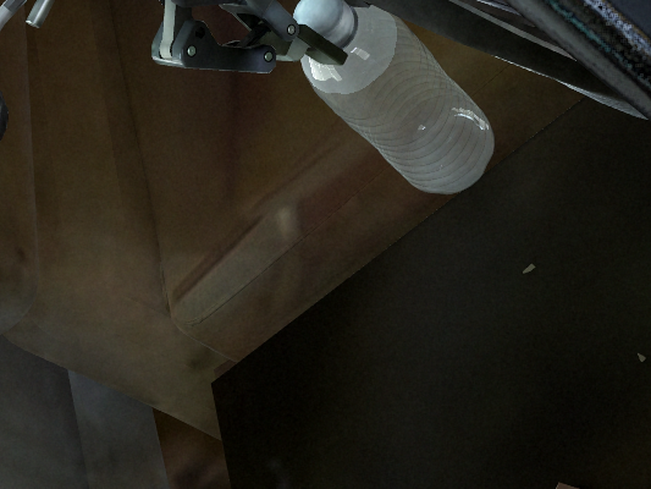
depth from camera for the clear plastic water bottle at 369,93
Use m.
1.00 m
How far are point 136,70 and the clear plastic water bottle at 369,93 from each other, in m?
1.10 m
which one is more distant point 136,70 or point 486,220
Point 136,70
i need the depth for point 324,336
Use m.
1.65 m
